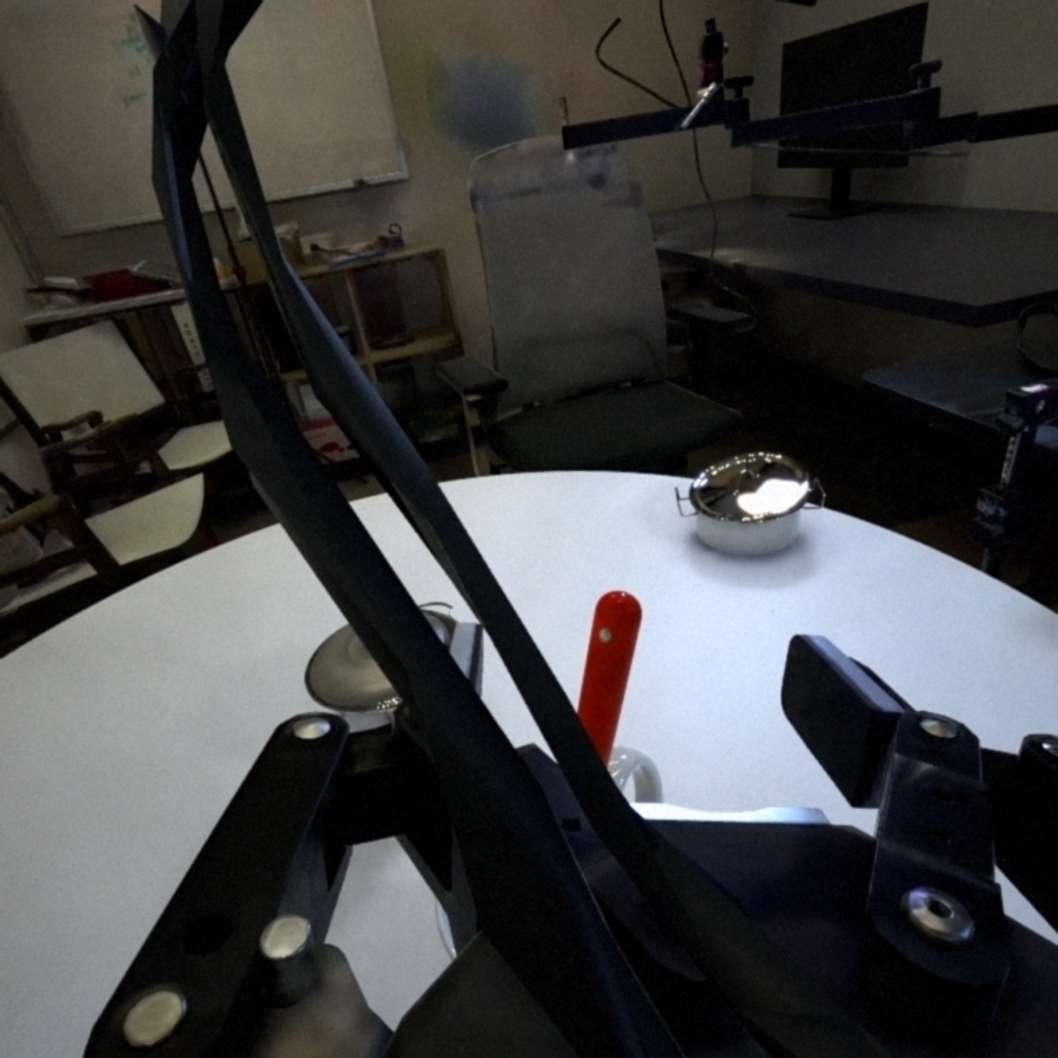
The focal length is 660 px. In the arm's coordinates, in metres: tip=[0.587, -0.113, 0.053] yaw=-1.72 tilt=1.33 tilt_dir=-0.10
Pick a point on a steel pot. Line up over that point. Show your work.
Steel pot: pixel (743, 543)
Spot straight below the gripper: (649, 895)
Error right in the image ≈ 0.134 m
Error up in the image ≈ 0.348 m
Image right, in the arm's axes = (cos(yaw), sin(yaw)) = (cos(-1.72), sin(-1.72)) = (-0.149, -0.989)
Image up, in the arm's axes = (-sin(yaw), cos(yaw)) = (0.989, -0.149)
Move = error right · image right + error up · image up = 0.134 · (-0.149, -0.989) + 0.348 · (0.989, -0.149) = (0.324, -0.184) m
Goal = tip + move = (0.587, -0.113) + (0.324, -0.184) = (0.911, -0.297) m
Length of the move = √(0.324² + (-0.184)²) = 0.373 m
Lined up already (within 0.02 m)? 0.373 ≥ 0.02, so no
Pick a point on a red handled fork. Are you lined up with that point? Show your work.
Red handled fork: pixel (615, 648)
Spot straight below the gripper: (649, 895)
Error right in the image ≈ -0.001 m
Error up in the image ≈ 0.058 m
Image right, in the arm's axes = (cos(yaw), sin(yaw)) = (cos(-1.72), sin(-1.72)) = (-0.149, -0.989)
Image up, in the arm's axes = (-sin(yaw), cos(yaw)) = (0.989, -0.149)
Move = error right · image right + error up · image up = -0.001 · (-0.149, -0.989) + 0.058 · (0.989, -0.149) = (0.058, -0.008) m
Goal = tip + move = (0.587, -0.113) + (0.058, -0.008) = (0.645, -0.121) m
Length of the move = √(0.058² + (-0.008)²) = 0.059 m
Lined up (within 0.02 m)? 0.059 ≥ 0.02, so no
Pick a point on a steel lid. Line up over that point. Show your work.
Steel lid: pixel (734, 482)
Spot straight below the gripper: (649, 895)
Error right in the image ≈ 0.139 m
Error up in the image ≈ 0.394 m
Image right, in the arm's axes = (cos(yaw), sin(yaw)) = (cos(-1.72), sin(-1.72)) = (-0.149, -0.989)
Image up, in the arm's axes = (-sin(yaw), cos(yaw)) = (0.989, -0.149)
Move = error right · image right + error up · image up = 0.139 · (-0.149, -0.989) + 0.394 · (0.989, -0.149) = (0.369, -0.196) m
Goal = tip + move = (0.587, -0.113) + (0.369, -0.196) = (0.956, -0.309) m
Length of the move = √(0.369² + (-0.196)²) = 0.418 m
Lined up already (within 0.02 m)? 0.418 ≥ 0.02, so no
